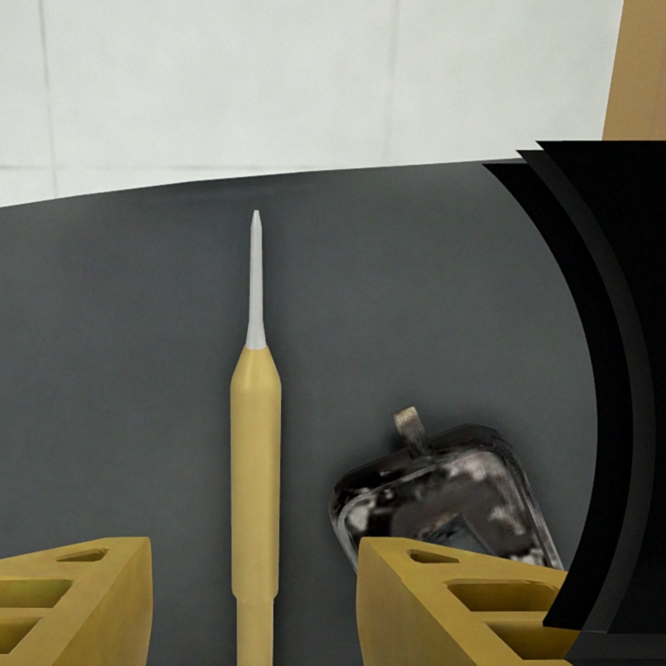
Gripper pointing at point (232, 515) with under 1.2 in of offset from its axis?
Yes
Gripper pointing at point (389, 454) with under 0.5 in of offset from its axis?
No
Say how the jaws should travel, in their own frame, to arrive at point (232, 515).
Left by 0.1 in, then down by 0.7 in, then forward by 1.6 in
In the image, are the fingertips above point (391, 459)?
No
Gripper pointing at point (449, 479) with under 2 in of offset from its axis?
Yes
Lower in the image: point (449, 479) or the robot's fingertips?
The robot's fingertips
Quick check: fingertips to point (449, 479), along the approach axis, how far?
~1.5 in
